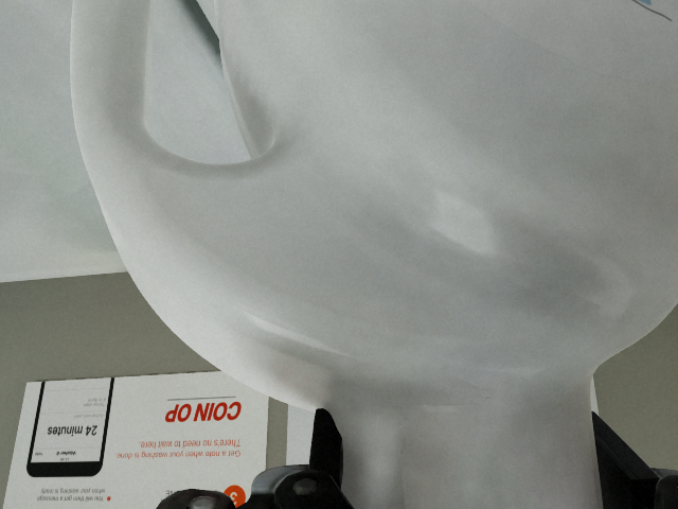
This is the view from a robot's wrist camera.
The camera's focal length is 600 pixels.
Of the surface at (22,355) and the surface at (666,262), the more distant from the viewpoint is the surface at (22,355).
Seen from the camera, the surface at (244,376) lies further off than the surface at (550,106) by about 0.032 m.
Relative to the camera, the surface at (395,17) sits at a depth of 0.128 m.
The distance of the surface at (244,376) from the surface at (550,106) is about 0.100 m.
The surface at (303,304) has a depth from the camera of 0.116 m.
